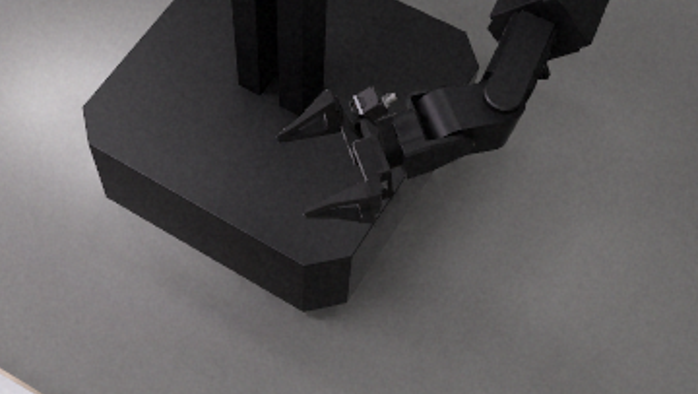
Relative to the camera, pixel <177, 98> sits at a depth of 1.97 m.
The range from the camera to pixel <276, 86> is 1.99 m.
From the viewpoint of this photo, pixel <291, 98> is 1.92 m away.
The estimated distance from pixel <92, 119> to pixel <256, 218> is 0.39 m.
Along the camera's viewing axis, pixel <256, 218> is 1.85 m out.
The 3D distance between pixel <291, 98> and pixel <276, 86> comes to 0.08 m.
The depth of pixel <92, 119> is 1.93 m.
